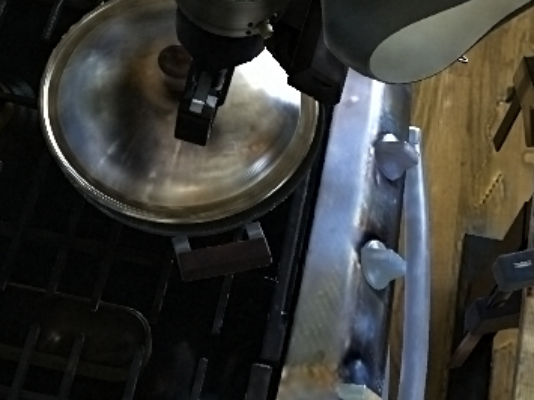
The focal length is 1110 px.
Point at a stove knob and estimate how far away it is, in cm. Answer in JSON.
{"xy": [384, 266], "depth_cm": 109.7}
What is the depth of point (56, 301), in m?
1.062
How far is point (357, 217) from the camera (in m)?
1.116
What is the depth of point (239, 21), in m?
0.776
